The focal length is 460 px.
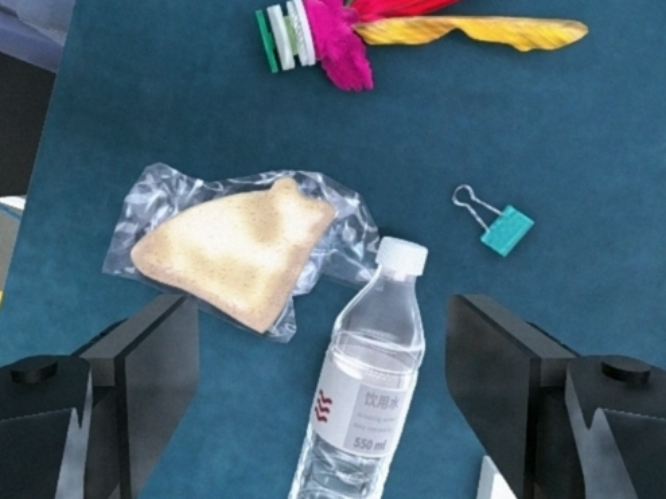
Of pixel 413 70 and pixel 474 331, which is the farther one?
pixel 413 70

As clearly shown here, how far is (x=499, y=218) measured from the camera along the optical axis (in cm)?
33.8

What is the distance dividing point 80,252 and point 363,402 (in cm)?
22.4

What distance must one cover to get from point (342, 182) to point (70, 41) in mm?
210

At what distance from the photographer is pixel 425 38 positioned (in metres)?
0.287

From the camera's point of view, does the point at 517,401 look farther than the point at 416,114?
No

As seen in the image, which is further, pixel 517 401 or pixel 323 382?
pixel 323 382

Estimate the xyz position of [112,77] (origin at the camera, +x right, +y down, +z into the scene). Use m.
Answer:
(-0.153, -0.119, 0.306)

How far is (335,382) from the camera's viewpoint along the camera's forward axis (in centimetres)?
29.9

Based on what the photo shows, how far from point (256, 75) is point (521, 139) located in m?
0.193

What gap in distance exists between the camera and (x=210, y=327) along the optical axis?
1.119ft

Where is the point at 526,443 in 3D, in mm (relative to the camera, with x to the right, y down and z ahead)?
(27, 27, 67)

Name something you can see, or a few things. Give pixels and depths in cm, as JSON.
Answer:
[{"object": "teal binder clip", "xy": [501, 236], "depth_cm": 33.5}, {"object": "bread slice", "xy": [254, 238], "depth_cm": 31.1}, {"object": "clear water bottle", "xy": [328, 466], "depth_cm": 30.3}]

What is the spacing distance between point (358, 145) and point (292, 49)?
80 mm

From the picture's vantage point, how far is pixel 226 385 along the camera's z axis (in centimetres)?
35.0

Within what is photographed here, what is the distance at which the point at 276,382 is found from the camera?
13.84 inches

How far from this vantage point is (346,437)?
0.296m

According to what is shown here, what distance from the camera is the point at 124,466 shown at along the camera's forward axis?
0.065 metres
